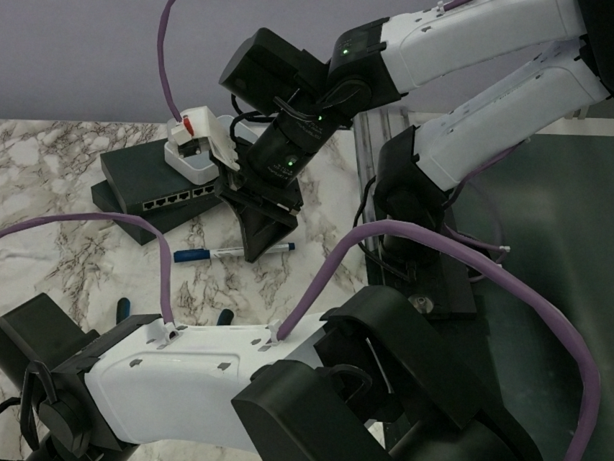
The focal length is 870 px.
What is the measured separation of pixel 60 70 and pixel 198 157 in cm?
29.7

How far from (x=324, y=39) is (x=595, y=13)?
0.50m

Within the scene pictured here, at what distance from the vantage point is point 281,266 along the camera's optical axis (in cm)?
100.3

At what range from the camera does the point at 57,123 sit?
1.18 metres

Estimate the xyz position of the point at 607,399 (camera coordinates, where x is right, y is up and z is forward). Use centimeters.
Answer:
(30.8, -17.3, 88.9)

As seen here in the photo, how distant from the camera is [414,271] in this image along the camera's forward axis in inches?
37.60

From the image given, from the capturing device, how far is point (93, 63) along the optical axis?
3.860 ft

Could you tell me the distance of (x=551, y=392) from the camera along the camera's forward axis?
891mm

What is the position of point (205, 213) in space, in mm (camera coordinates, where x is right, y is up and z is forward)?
(-124, 21, 1062)

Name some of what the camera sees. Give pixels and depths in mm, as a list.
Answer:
- dark grey network switch [145, 191]: 1003 mm

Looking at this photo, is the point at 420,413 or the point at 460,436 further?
the point at 420,413

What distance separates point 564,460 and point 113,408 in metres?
0.27

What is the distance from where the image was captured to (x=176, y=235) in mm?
1030

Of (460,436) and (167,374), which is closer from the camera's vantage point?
(460,436)

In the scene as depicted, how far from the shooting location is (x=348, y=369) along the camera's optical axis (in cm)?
36.7

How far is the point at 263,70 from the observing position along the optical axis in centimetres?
84.4

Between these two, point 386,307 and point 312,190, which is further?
point 312,190

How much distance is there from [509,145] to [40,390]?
0.51 meters
